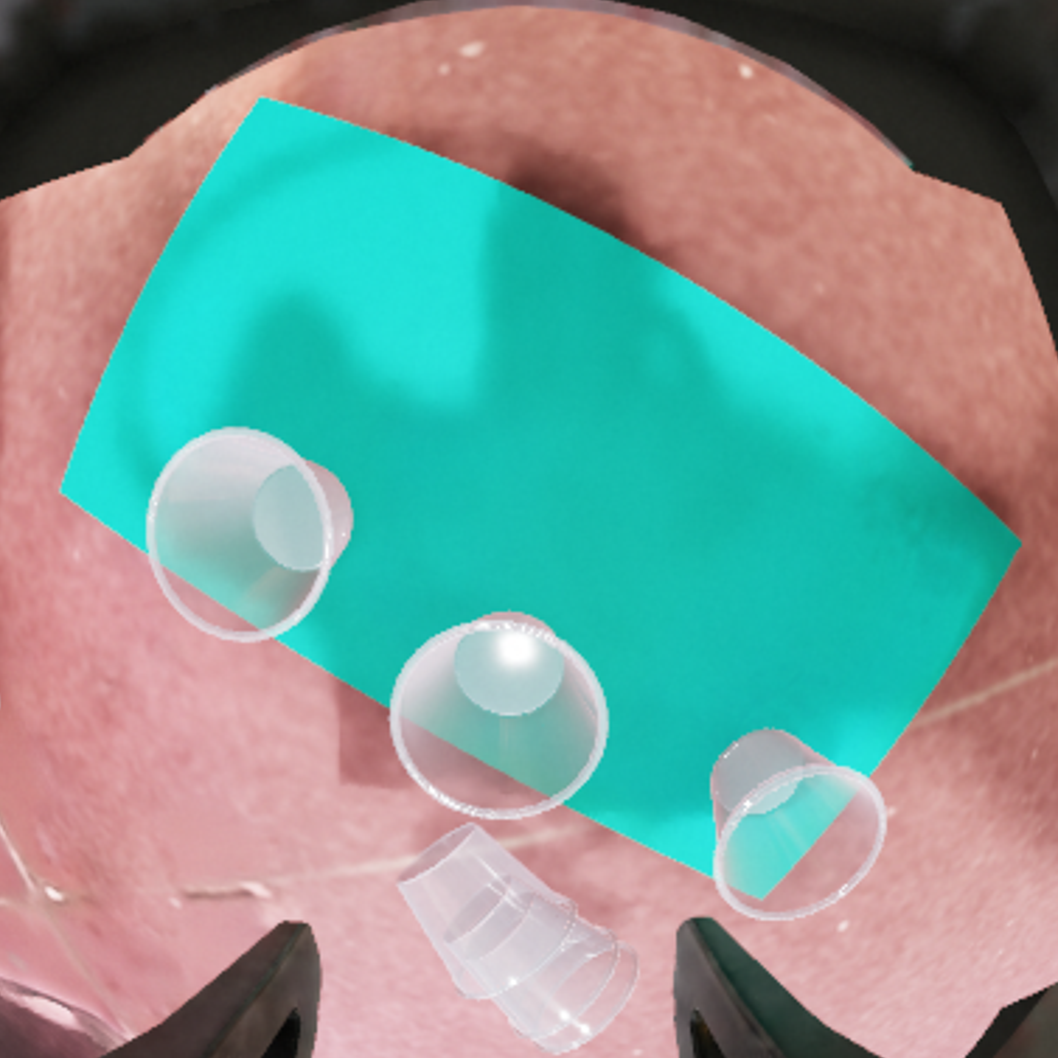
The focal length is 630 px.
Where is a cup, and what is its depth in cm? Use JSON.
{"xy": [467, 697], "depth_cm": 15.3}
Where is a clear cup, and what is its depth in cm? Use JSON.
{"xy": [798, 851], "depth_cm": 13.8}
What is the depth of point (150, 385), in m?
0.142
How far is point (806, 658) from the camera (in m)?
0.145
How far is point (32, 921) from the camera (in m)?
0.202
